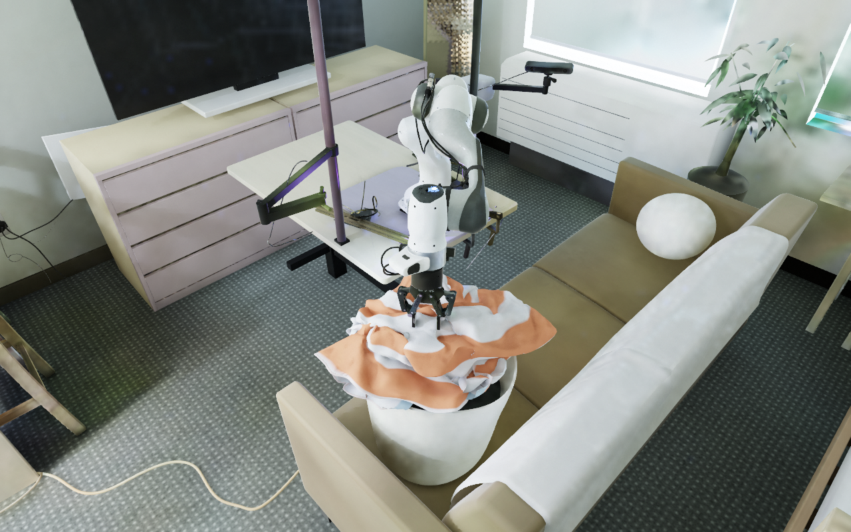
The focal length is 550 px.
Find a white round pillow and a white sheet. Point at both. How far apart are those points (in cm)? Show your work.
White round pillow: pixel (677, 215), depth ~ 216.0 cm
White sheet: pixel (612, 412), depth ~ 127.0 cm
Gap in the image plane ~ 77.3 cm
Depth gap = 216.0 - 127.0 = 89.0 cm
Total distance = sqrt(gap in the image plane**2 + depth gap**2) = sqrt(77.3**2 + 89.0**2) = 117.9 cm
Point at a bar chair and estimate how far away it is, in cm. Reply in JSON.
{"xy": [8, 366], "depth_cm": 190.8}
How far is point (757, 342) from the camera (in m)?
2.551
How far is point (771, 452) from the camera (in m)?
2.111
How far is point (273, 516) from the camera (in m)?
1.949
